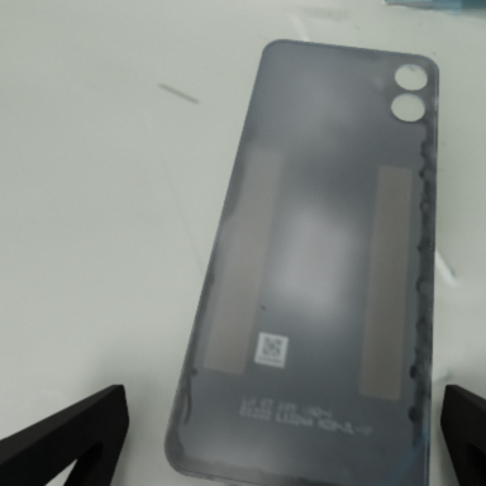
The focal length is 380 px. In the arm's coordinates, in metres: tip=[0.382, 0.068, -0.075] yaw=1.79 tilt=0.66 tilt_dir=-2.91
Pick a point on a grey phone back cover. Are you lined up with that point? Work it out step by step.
Grey phone back cover: pixel (319, 132)
Where the gripper would land, going straight down: (285, 401)
Error right in the picture ≈ 0.014 m
Error up in the picture ≈ 0.097 m
Picture right, in the arm's axes = (cos(yaw), sin(yaw)) = (cos(1.79), sin(1.79)) = (-0.217, 0.976)
Picture up, in the arm's axes = (-sin(yaw), cos(yaw)) = (-0.976, -0.217)
Move = error right · picture right + error up · picture up = 0.014 · (-0.217, 0.976) + 0.097 · (-0.976, -0.217) = (-0.098, -0.007) m
Target = tip + move = (0.382, 0.068) + (-0.098, -0.007) = (0.284, 0.061) m
Distance to move = √((-0.098)² + (-0.007)²) = 0.098 m
Lined up (within 0.02 m)? 0.098 ≥ 0.02, so no
